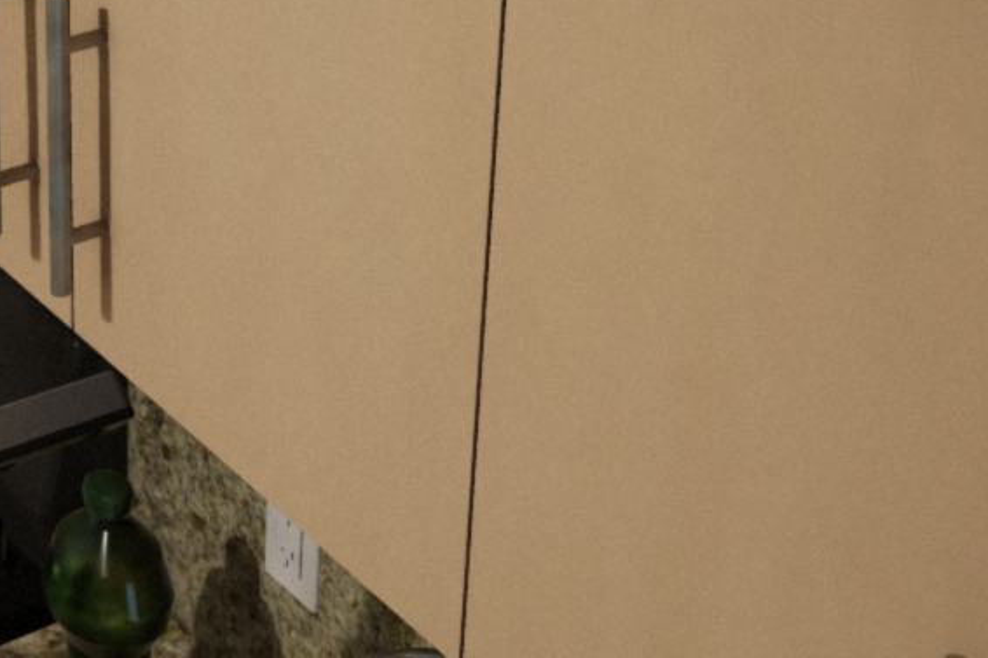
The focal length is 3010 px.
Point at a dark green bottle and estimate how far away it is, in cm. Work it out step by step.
Pixel: (117, 564)
Edge pixels: (41, 582), (174, 582)
Apparent size = 174 - 41 = 133 px
Real size ≈ 10.0 cm
Distance from the camera = focal length * real size / apparent size = 3010 * 10.0 / 133 = 226.3 cm
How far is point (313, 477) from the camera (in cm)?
166.5
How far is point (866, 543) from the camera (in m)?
1.301
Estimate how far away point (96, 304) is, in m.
1.814
